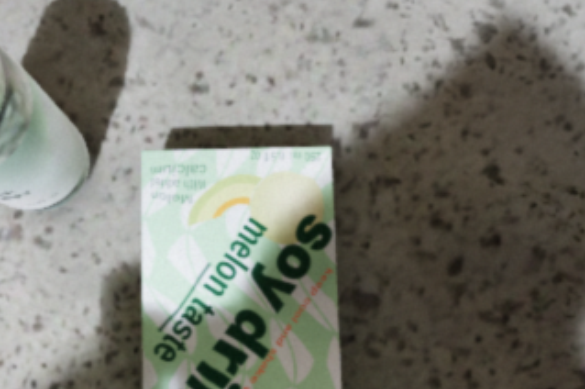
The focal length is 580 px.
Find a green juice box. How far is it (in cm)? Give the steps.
Location: (259, 279)
Opposite edges: (141, 314), (337, 309)
Size in the image = sqrt((337 - 141)^2 + (314 - 309)^2) = 196 px
Physical size: about 6.5 cm
Distance from the camera = focal length * physical size / size in the image = 580 * 6.5 / 196 = 19.2 cm
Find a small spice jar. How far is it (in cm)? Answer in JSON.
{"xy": [6, 171], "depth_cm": 16.8}
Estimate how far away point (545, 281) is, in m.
0.23
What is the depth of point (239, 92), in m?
0.24
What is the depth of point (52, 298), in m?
0.23
